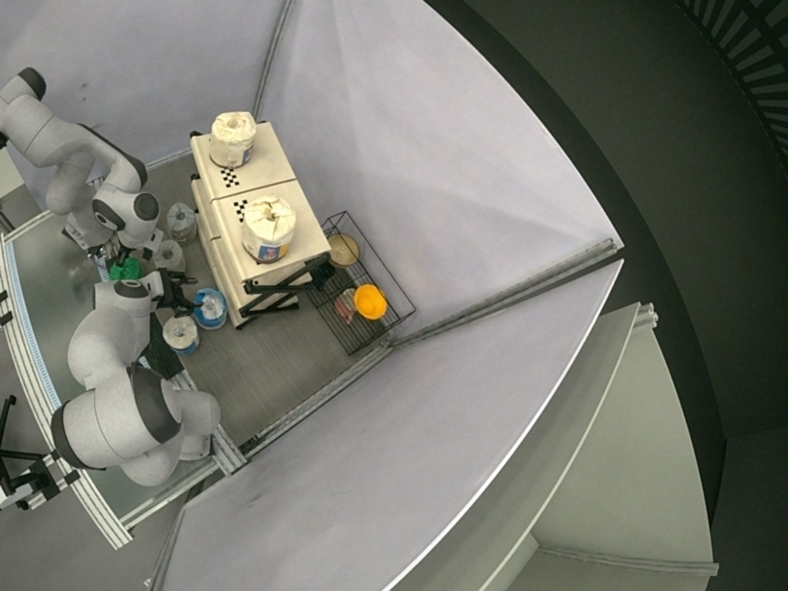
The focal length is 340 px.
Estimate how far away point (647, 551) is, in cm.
84.1
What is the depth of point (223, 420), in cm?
97.7
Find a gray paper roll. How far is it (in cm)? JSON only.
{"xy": [178, 215], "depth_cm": 101.4}
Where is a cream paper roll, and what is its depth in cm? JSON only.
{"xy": [225, 133], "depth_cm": 70.6}
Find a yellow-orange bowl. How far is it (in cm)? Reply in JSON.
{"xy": [369, 298], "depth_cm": 121.2}
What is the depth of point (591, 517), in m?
1.014
